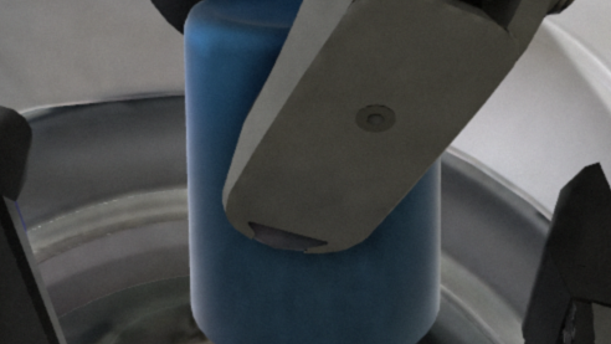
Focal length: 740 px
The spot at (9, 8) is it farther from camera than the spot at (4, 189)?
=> yes
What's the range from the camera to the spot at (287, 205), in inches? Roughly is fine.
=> 4
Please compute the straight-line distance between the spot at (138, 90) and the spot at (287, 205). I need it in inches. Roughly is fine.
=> 12
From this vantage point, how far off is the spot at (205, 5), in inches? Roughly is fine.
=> 4
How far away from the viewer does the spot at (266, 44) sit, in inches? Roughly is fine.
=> 4
